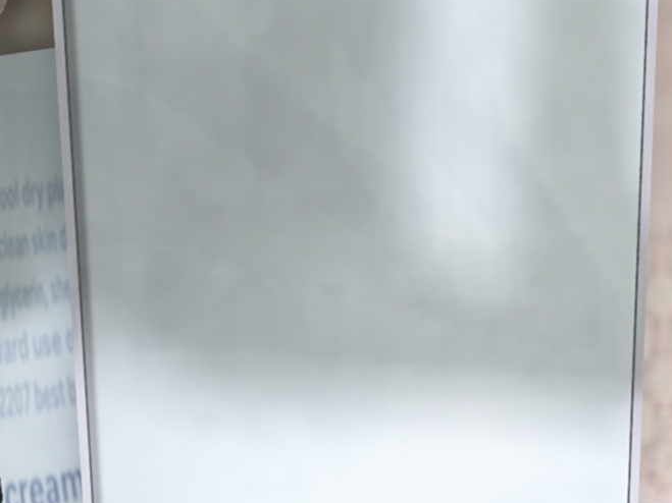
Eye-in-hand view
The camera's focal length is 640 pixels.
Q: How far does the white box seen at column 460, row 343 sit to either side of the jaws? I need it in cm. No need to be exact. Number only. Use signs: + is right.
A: 1
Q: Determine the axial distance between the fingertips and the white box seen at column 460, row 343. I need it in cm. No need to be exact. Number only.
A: 2
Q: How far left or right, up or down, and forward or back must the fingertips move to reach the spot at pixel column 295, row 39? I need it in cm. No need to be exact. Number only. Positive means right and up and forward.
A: [-1, 5, 3]
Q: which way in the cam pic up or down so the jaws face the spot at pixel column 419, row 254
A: up
